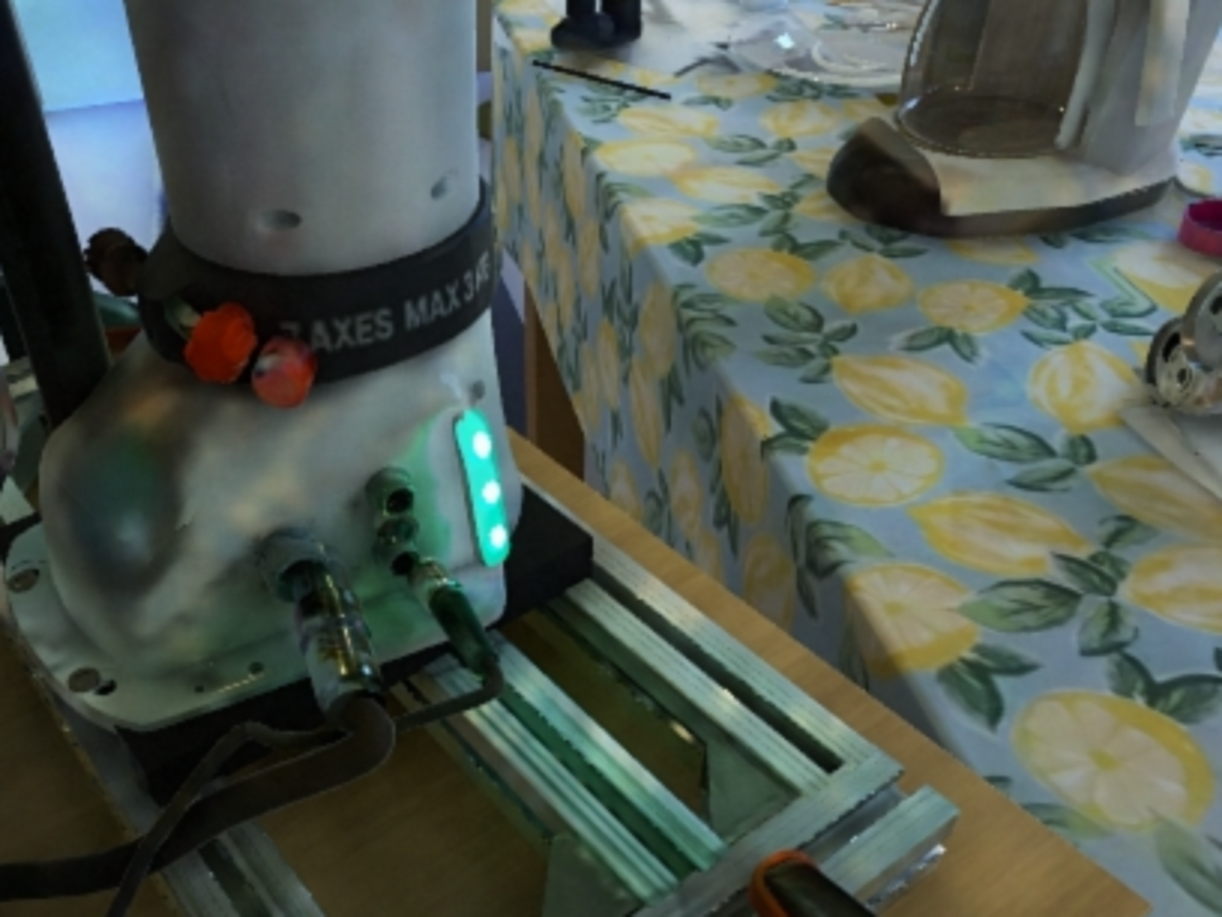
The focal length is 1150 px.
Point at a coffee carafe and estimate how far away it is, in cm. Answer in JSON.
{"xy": [965, 94], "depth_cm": 81.4}
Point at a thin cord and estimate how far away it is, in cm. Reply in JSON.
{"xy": [163, 825], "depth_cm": 37.1}
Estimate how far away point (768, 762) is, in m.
0.416
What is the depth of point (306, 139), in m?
0.344
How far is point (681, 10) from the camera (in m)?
1.264
